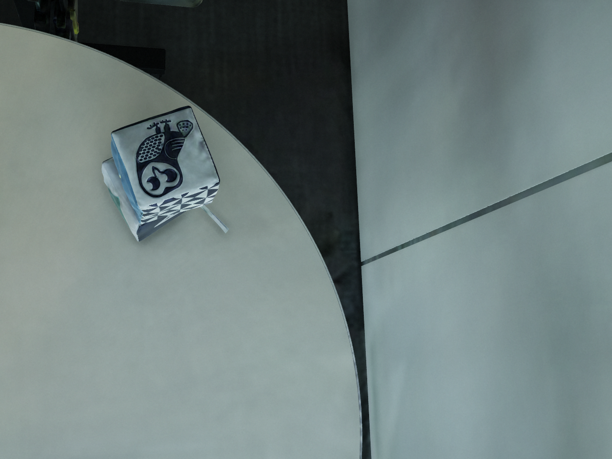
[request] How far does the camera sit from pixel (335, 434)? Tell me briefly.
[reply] The depth is 81.6 centimetres.
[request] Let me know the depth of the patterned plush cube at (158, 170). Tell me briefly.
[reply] Looks like 65.6 centimetres.
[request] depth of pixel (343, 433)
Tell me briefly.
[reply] About 81.8 centimetres.
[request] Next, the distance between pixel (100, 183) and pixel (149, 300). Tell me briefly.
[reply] About 14.2 centimetres, straight-line.
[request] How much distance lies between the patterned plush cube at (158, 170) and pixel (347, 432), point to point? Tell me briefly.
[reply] approx 37.7 centimetres
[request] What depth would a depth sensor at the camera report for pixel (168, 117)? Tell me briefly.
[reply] It's about 67.0 centimetres away.
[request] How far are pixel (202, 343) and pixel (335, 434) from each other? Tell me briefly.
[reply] About 18.4 centimetres, straight-line.
